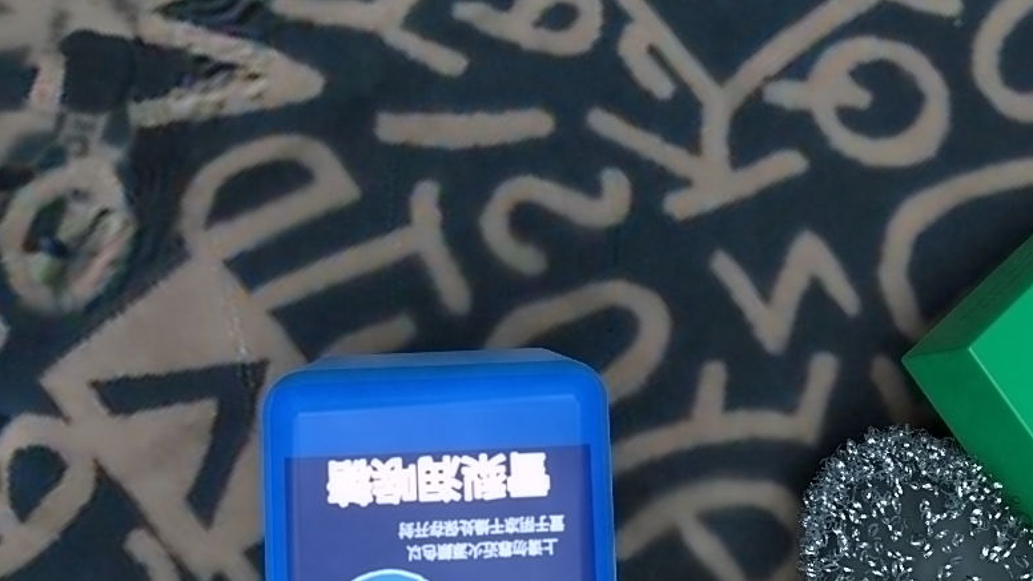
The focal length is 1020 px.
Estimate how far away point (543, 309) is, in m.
0.21
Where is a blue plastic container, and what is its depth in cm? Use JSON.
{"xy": [389, 517], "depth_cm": 14.8}
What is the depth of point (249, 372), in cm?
20.4
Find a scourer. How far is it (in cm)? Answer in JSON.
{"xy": [903, 571], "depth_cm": 18.1}
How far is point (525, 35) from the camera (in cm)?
21.1
